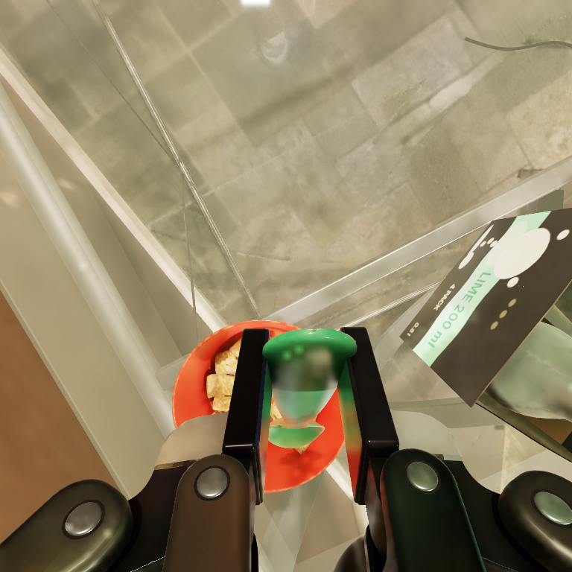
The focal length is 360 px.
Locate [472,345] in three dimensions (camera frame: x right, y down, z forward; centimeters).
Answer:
(10.1, 3.2, 19.3)

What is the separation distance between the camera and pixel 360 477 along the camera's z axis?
0.235 feet

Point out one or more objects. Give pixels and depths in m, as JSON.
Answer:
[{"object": "cereal square", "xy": [229, 366], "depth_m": 0.266}, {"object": "green spoon", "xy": [319, 358], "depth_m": 0.083}]

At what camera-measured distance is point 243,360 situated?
8.4cm

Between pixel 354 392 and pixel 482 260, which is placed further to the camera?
pixel 482 260

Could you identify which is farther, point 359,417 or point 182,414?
point 182,414

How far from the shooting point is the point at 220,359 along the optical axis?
26.5cm

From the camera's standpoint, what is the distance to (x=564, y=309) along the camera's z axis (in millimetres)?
183

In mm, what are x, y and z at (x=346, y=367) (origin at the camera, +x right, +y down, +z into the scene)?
(14, 19, 85)

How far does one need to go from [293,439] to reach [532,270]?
158 millimetres

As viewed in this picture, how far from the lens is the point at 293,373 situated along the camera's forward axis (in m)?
0.091

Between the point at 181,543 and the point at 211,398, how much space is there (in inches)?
9.40

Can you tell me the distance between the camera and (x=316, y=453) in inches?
10.02

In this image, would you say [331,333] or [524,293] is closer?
[331,333]

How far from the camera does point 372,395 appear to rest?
75 millimetres

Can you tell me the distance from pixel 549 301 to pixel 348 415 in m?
0.134

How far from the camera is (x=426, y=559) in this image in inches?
1.89
